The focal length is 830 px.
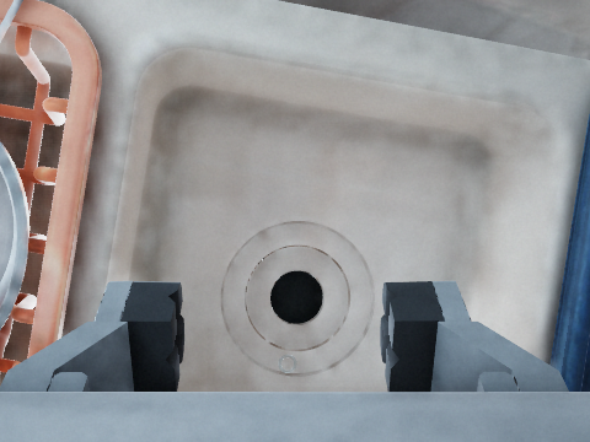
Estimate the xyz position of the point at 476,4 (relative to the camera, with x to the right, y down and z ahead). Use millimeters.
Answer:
(79, -94, 361)

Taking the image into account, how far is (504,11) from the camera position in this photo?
0.36 metres

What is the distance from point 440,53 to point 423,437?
0.16 metres

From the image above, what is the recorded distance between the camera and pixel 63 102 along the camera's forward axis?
0.23 meters

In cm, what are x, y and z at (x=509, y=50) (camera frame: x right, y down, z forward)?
(6.6, -5.3, 25.7)

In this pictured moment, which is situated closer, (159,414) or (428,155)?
(159,414)

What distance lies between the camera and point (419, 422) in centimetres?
11.5

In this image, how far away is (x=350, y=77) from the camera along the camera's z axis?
0.25 m

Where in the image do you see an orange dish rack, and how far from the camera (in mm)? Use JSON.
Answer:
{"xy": [63, 27], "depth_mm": 228}

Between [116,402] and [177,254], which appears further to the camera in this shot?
[177,254]

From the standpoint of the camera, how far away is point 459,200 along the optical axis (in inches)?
12.17

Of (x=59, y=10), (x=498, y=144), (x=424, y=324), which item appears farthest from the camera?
(x=498, y=144)

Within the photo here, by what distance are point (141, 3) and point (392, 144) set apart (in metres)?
0.11

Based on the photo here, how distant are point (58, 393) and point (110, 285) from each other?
0.04 metres

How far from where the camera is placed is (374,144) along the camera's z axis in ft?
1.00

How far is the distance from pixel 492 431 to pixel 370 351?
0.631 ft

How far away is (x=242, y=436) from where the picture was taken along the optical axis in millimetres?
112

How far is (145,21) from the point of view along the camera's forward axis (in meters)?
0.24
